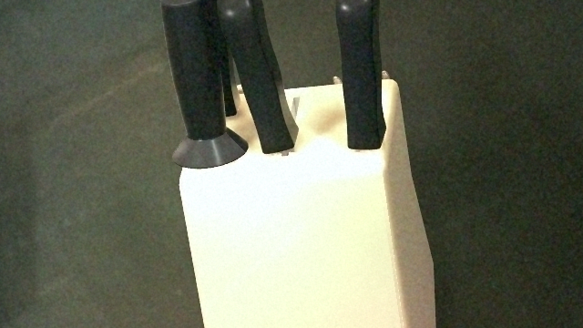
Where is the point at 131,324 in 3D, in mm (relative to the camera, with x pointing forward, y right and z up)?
(736, -62, -63)

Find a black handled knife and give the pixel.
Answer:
(362, 129)

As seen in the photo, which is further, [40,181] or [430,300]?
[40,181]

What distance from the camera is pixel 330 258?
1.998 ft

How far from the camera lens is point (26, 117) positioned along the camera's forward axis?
0.80m

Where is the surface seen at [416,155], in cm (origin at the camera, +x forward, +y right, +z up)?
(75.4, 5.0, 0.3)

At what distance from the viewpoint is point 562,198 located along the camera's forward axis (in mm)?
733

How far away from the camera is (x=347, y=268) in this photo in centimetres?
61.0

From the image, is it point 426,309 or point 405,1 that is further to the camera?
point 405,1

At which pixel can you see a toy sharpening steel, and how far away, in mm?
(195,79), 597 mm

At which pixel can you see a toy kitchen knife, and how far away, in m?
(251, 66), 0.595 m

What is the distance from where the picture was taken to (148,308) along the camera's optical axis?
73.8 cm

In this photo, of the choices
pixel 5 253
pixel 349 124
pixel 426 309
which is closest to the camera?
pixel 349 124

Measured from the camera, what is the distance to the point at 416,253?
0.66 metres

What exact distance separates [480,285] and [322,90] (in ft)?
0.38

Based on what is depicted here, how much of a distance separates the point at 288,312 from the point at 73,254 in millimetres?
163

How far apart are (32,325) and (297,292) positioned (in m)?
0.17

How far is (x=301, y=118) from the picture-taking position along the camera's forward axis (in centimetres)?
63.1

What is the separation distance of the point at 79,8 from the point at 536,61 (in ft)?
0.66

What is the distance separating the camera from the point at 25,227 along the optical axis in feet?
2.52
